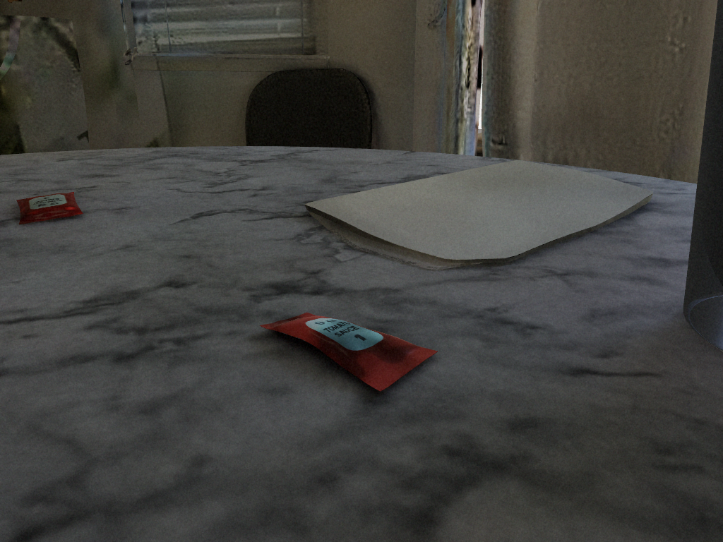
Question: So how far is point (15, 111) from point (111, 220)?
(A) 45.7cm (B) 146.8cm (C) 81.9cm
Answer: B

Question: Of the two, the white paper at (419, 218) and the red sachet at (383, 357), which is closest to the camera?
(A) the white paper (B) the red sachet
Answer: B

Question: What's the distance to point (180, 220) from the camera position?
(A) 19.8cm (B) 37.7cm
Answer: B

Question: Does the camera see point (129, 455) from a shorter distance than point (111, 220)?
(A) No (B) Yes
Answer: B

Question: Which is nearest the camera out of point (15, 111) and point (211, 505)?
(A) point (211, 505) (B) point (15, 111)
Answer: A

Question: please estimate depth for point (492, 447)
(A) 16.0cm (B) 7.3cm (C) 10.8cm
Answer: A

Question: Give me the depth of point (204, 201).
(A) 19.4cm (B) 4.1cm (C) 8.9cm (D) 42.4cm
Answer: D

